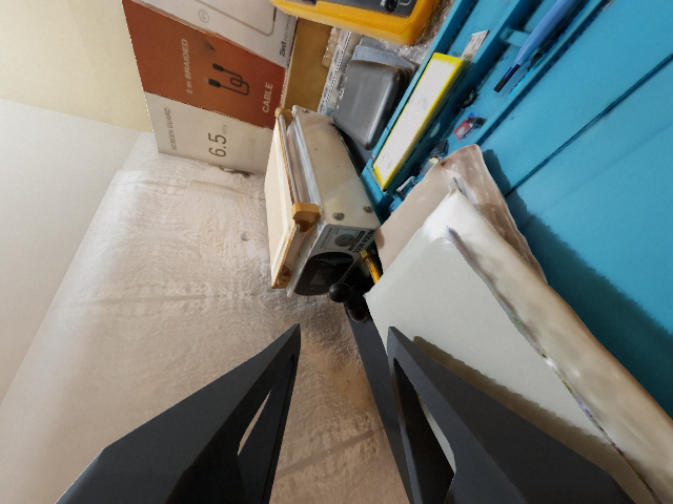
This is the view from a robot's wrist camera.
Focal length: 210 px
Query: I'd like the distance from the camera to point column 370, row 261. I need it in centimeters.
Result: 20.3 centimetres
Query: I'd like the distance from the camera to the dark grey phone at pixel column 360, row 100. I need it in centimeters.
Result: 22.3 centimetres
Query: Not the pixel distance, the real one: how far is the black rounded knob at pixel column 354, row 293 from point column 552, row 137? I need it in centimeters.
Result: 19.5 centimetres
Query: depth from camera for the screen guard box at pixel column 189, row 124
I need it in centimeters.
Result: 34.2 centimetres
